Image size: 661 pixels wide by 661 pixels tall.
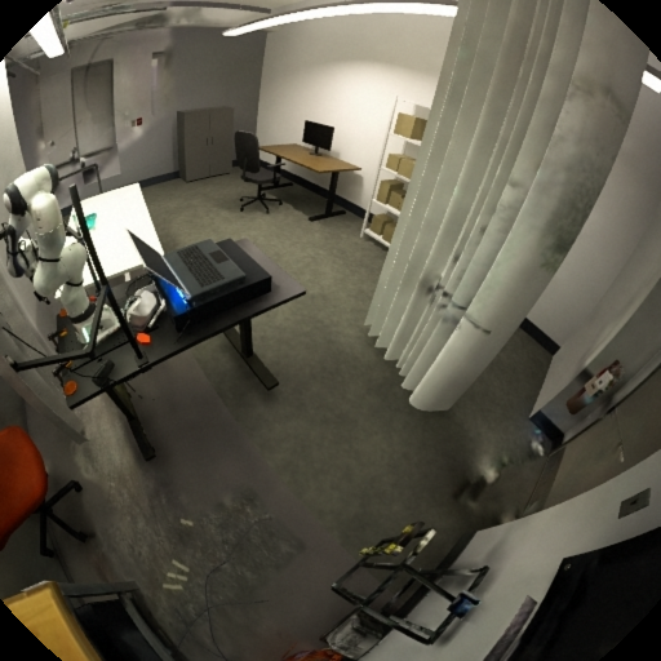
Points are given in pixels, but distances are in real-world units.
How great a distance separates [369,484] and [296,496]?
1.434 ft

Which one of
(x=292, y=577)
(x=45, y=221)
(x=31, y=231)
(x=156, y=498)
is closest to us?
(x=45, y=221)

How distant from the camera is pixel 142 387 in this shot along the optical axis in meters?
1.713

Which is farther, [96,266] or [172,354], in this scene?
[172,354]

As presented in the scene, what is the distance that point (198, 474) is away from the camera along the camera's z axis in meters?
1.425

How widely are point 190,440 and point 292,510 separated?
733 mm

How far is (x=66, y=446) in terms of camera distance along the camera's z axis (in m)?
1.269

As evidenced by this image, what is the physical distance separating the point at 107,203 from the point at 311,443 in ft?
9.020

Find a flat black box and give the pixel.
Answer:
[251, 269]

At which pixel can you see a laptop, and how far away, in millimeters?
(199, 267), 1217 millimeters

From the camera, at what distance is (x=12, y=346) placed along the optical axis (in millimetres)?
792

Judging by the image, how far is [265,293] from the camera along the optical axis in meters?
1.342

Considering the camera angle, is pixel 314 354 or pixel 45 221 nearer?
pixel 45 221

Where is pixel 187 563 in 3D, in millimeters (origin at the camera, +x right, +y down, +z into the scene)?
(-744, 1215, 1059)

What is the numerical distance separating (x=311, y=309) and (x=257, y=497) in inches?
62.18

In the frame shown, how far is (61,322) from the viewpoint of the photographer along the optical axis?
100.1cm

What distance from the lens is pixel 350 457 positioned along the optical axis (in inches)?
65.59

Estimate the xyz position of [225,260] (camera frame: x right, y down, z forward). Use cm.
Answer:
(-49.1, -32.8, 128.3)

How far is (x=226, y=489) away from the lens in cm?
140.2

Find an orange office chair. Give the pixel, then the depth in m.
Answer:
(31, 474), 0.690 m
